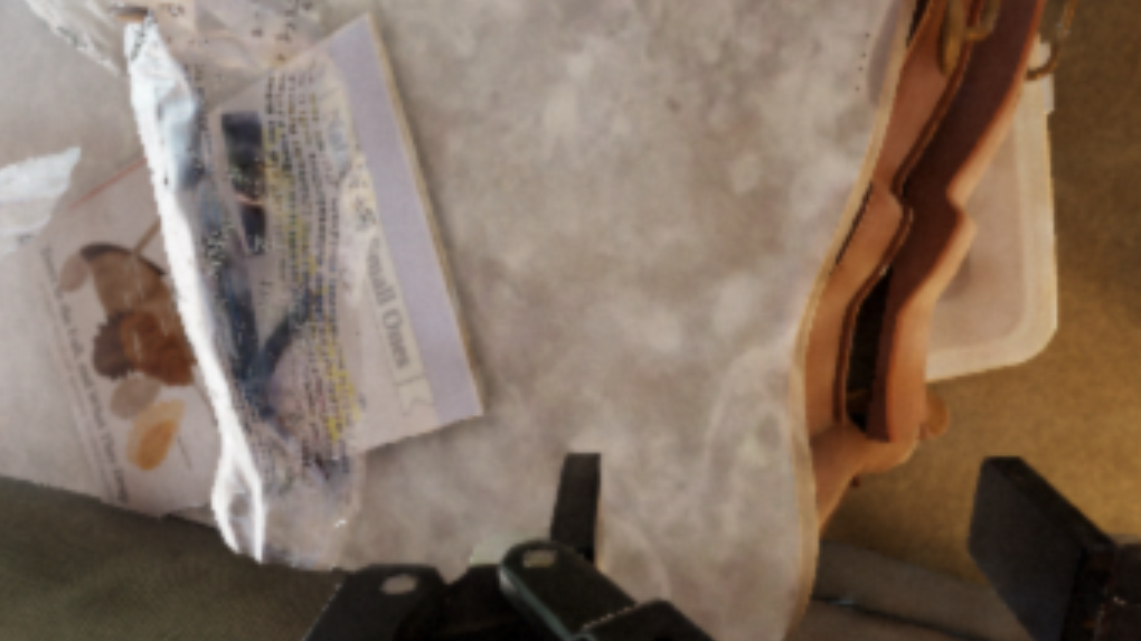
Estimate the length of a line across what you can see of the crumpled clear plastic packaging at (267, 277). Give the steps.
Physical size ≈ 7.9 cm
Endpoints: (171, 297), (368, 257)
Apparent size = sqrt((368 - 171)^2 + (297 - 257)^2) = 201 px
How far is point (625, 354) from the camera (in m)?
0.28
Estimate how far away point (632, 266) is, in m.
0.28
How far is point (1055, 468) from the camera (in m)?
0.73
